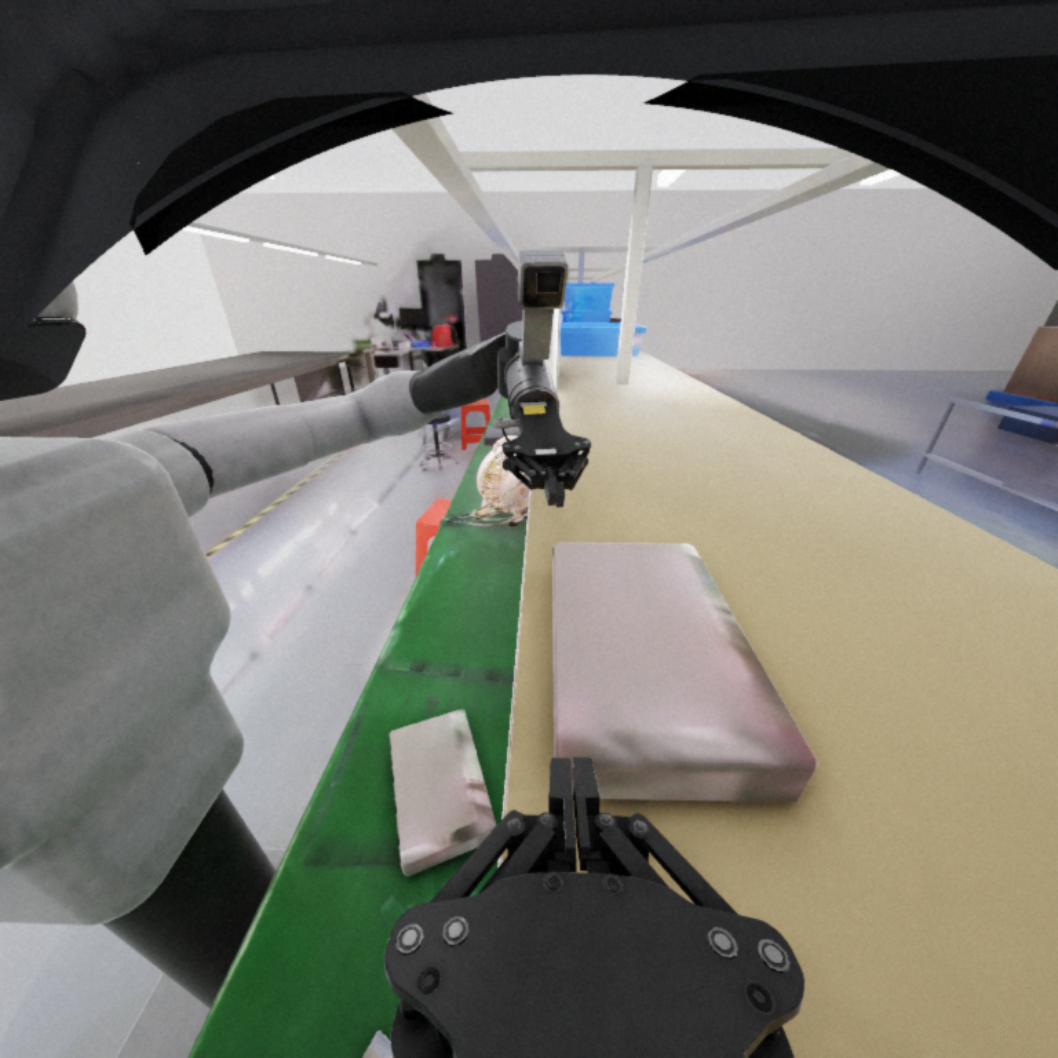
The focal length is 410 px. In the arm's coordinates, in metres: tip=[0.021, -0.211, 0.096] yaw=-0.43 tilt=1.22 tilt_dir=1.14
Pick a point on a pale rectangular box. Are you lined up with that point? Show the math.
Pale rectangular box: at (633, 701)
Going straight down, the gripper lands at: (565, 834)
Gap right in the image: about 0.035 m
Gap up in the image: about 0.050 m
Image right, in the arm's axes = (cos(yaw), sin(yaw)) = (cos(-0.43), sin(-0.43)) = (0.909, -0.417)
Image up, in the arm's axes = (-sin(yaw), cos(yaw)) = (0.417, 0.909)
Move = gap right * image right + gap up * image up = 0.035 * (0.909, -0.417) + 0.050 * (0.417, 0.909) = (0.053, 0.031) m
New position = tip + move = (0.021, -0.211) + (0.053, 0.031) = (0.074, -0.180) m
Distance to move = sqrt(0.053^2 + 0.031^2) = 0.061 m
Lined up (within 0.02 m)? 0.061 >= 0.02, so no
